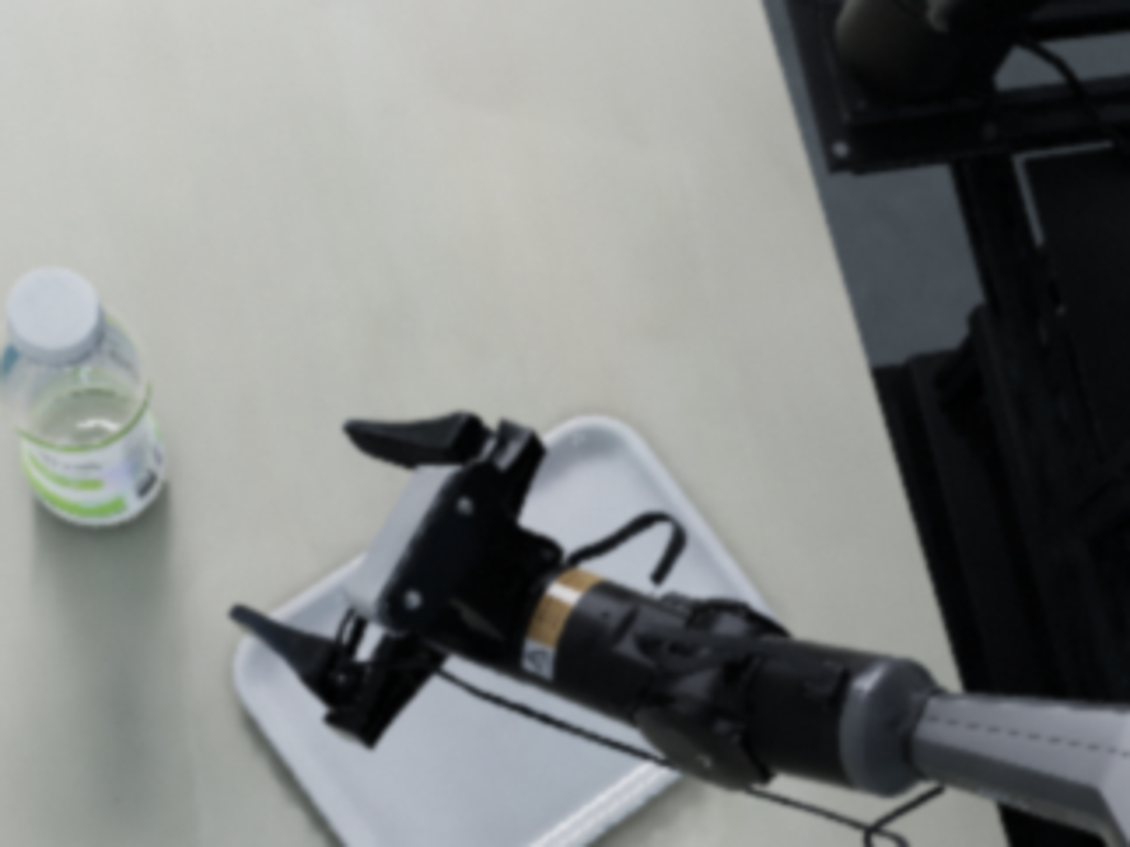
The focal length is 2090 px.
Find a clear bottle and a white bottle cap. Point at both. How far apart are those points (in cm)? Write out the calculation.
Clear bottle: pixel (120, 460), depth ≈ 103.0 cm
White bottle cap: pixel (54, 299), depth ≈ 90.1 cm
Difference in the image plane ≈ 5.9 cm
Depth difference = 103.0 - 90.1 = 12.9 cm
Total distance = sqrt(difference in the image plane^2 + depth difference^2) = sqrt(5.9^2 + 12.9^2) = 14.2 cm
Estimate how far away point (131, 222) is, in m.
1.151
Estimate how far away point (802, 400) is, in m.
1.204
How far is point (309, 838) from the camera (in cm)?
109.1
